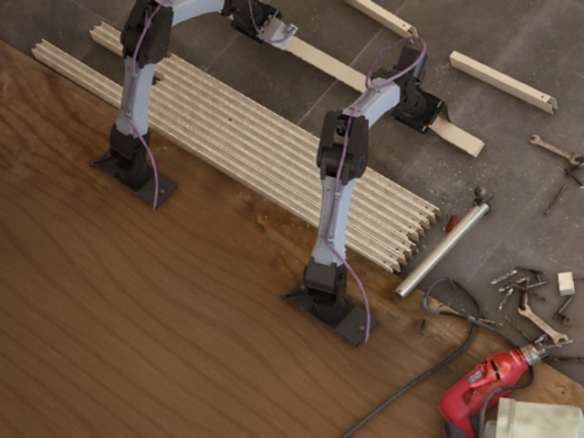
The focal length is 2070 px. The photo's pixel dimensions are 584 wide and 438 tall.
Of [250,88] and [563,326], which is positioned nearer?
[563,326]

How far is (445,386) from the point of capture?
4336mm

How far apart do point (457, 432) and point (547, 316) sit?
0.358 m

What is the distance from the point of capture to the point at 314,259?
4.382 meters

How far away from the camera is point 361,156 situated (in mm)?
4300

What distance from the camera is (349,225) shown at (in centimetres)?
458.6

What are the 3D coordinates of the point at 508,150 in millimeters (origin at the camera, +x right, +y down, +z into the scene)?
(487, -155, 4649)

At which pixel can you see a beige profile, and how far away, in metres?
(466, 66), 4.760 metres

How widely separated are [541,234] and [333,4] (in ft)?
2.799

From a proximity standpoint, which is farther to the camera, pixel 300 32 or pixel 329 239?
pixel 300 32

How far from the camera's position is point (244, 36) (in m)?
4.991

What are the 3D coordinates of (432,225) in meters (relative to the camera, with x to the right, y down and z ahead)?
(0.311, 0.015, 4.584)

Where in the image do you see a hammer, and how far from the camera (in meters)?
(484, 195), 4.506 meters

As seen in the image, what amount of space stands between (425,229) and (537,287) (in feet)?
0.975

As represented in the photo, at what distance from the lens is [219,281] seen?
459.9cm

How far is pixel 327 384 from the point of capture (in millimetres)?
4400

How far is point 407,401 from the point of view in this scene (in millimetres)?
4336

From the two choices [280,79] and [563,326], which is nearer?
[563,326]

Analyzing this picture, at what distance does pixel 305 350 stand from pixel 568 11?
105.2 centimetres
